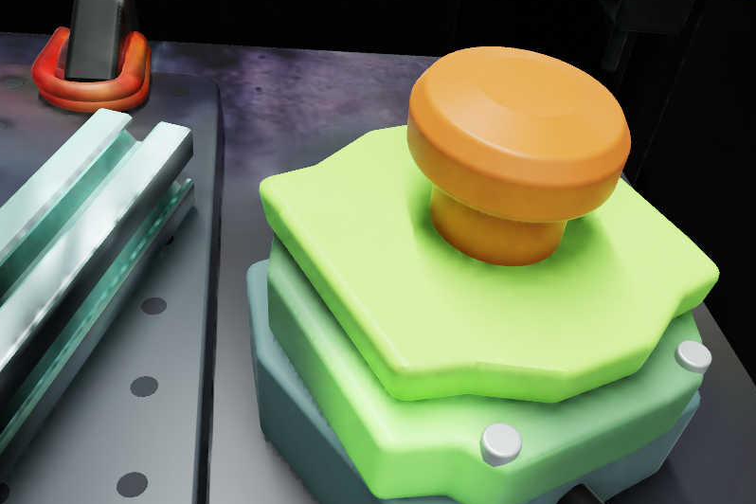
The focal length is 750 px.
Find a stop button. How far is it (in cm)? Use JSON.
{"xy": [485, 363], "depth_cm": 12.5}
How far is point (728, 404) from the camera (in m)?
0.210
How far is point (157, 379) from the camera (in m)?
0.170
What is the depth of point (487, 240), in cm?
13.8
